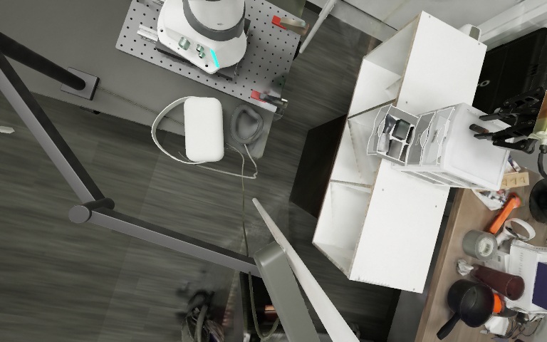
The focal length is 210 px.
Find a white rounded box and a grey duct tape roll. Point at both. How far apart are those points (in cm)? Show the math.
White rounded box: pixel (201, 112), depth ≈ 53.5 cm
Grey duct tape roll: pixel (487, 242), depth ≈ 83.9 cm
Gap across the image ≈ 113.4 cm
Depth gap = 83.9 - 53.5 = 30.4 cm
Straight-line distance = √(gap across the image² + depth gap²) = √(113.4² + 30.4²) = 117.4 cm
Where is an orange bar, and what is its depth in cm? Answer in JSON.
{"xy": [498, 221], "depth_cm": 86.0}
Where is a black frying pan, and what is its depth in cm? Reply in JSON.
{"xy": [465, 299], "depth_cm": 86.2}
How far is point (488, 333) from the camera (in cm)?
89.1
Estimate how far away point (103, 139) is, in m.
1.243
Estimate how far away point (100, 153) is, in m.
1.243
